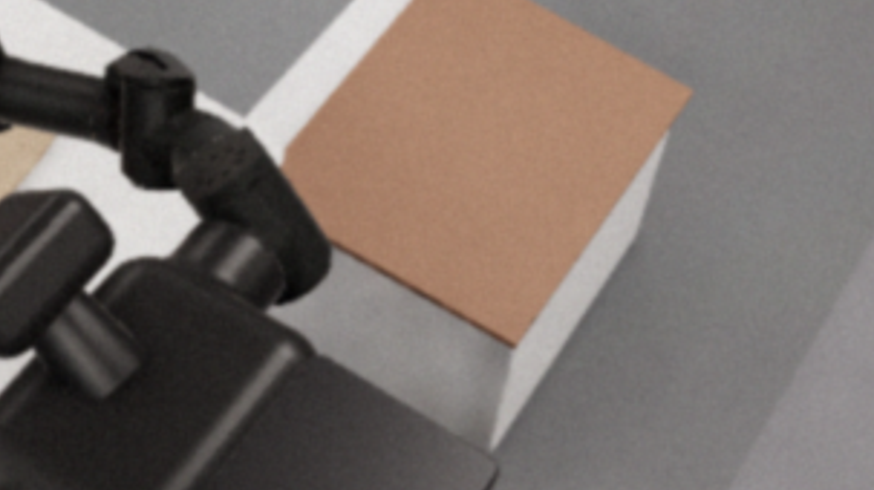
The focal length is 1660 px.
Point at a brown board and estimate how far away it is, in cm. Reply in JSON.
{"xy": [523, 148], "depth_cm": 274.6}
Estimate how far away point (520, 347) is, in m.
2.65
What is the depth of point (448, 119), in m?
2.75
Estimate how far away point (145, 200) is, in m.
2.18
